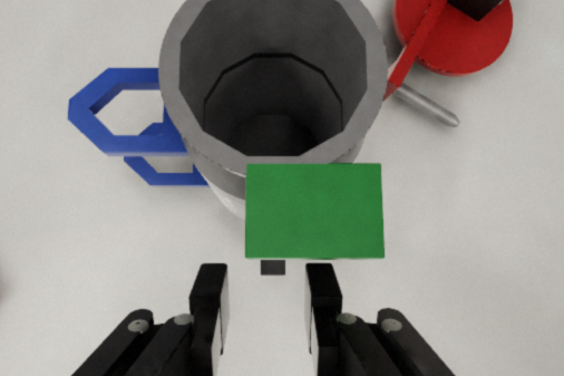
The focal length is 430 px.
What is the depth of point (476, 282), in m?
0.188
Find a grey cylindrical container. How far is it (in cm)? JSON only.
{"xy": [285, 152], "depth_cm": 18.8}
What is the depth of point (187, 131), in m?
0.097
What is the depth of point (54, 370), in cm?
18.2
